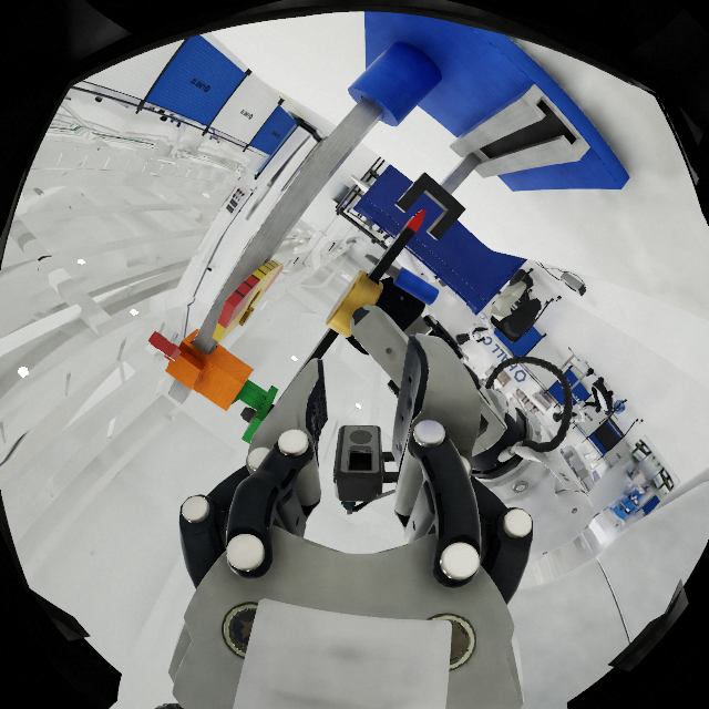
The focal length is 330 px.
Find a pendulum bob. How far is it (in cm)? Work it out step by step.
Position in the image: (343, 309)
Edges: (335, 331), (371, 280)
Span in the image = sqrt((371 - 335)**2 + (331 - 280)**2) = 62 px
Physical span ~ 3.6 cm
Distance = focal length * physical span / span in the image = 330 * 3.6 / 62 = 19.2 cm
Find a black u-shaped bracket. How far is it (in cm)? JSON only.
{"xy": [464, 168], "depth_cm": 19.8}
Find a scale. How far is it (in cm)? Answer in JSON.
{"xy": [232, 312], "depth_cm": 15.3}
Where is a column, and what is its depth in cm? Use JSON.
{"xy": [286, 218], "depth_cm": 17.0}
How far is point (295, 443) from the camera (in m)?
0.083
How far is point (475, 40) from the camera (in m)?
0.084
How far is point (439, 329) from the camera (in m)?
0.227
